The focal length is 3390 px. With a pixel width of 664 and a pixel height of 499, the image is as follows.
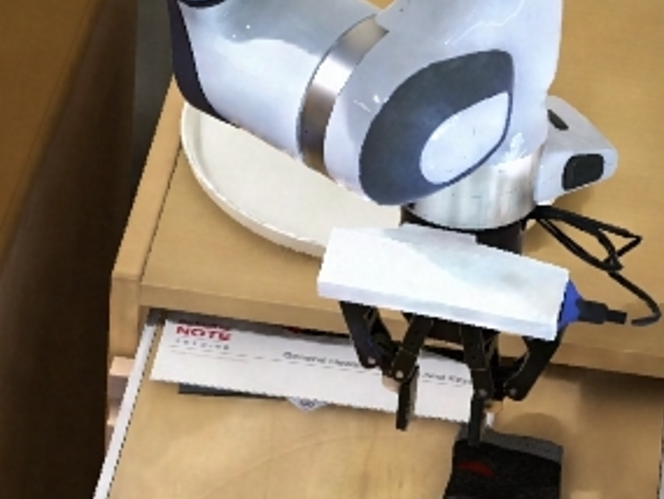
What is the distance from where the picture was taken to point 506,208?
1.914 m

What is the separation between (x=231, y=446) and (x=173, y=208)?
20.0 cm

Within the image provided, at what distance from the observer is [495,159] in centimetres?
189.0

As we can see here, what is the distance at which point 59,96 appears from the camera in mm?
2398

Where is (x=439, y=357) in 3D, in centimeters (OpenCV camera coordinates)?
(6.9, 7.0, 218.3)

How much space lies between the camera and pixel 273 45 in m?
1.821

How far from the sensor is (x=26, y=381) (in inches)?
94.84

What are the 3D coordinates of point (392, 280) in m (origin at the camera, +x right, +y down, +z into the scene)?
(0.034, 0.017, 1.885)

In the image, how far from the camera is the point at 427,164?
5.922 feet

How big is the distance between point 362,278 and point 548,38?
0.554 ft

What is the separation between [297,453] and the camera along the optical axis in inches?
82.95

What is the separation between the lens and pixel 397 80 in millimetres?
1787

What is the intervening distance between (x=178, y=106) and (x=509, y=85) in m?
0.533

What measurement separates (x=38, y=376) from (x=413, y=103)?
2.424 ft

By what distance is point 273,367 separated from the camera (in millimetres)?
2164

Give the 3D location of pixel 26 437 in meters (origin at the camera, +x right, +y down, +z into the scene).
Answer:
(-0.219, 0.135, 2.445)

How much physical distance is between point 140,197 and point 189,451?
0.698 ft
